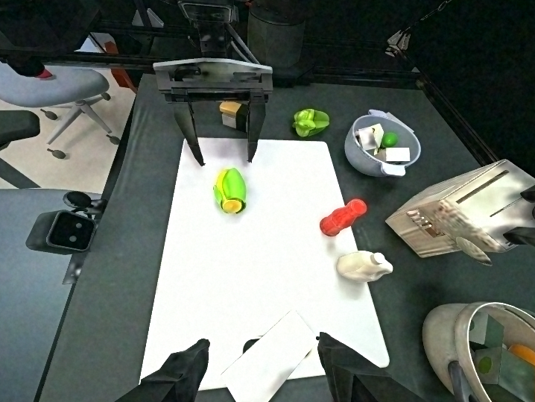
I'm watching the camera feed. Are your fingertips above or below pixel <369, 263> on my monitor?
below
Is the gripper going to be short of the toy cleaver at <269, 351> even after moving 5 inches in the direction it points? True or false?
false
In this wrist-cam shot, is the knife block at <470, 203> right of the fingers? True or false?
true
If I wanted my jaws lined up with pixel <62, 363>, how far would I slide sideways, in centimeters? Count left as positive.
+20.9
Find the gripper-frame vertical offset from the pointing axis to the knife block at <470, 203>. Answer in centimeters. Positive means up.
+6.4
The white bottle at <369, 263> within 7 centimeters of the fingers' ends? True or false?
false
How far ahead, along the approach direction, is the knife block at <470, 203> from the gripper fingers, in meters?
0.095
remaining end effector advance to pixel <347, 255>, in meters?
0.131
